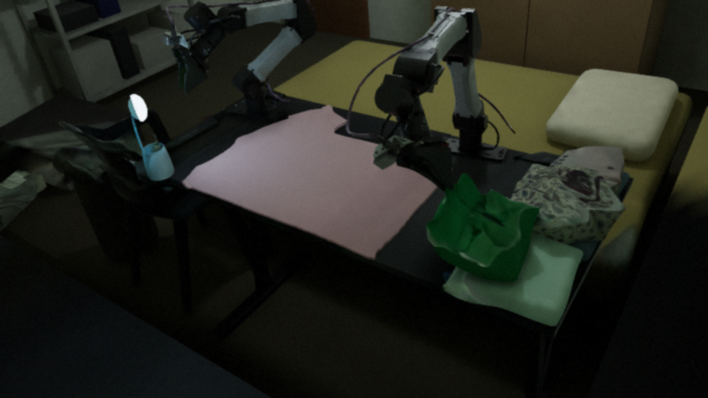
### From this vantage point, how far off is the pillow at x=601, y=113?
1: 7.1 ft 2: 4.1 ft
1: 7.1 ft

### Not the pixel distance, the real one: how far is the mint folded cloth at x=549, y=284 from the pillow at x=601, y=113?
1: 8.8 ft 2: 4.4 ft
2: 4.4 ft

### I'd like the distance from the camera to the glowing lamp at x=163, y=167.
1: 2.6 ft 2: 5.3 ft 3: 21.8 ft 4: 10.7 ft
2: 5.3 ft

### Estimate depth: the mint folded cloth at x=549, y=284.
1: 5.5 ft 2: 2.3 ft 3: 3.5 ft 4: 8.6 ft
3: 3.5 ft

### Let me know the depth of point x=248, y=14.
1: 2.6 ft 2: 1.2 ft 3: 0.6 ft 4: 5.6 ft
4: 5.6 ft

### In terms of depth, which comes first from the camera: the crumpled green cloth at x=475, y=230 or point x=304, y=229?
1: the crumpled green cloth at x=475, y=230 2: point x=304, y=229
1: the crumpled green cloth at x=475, y=230

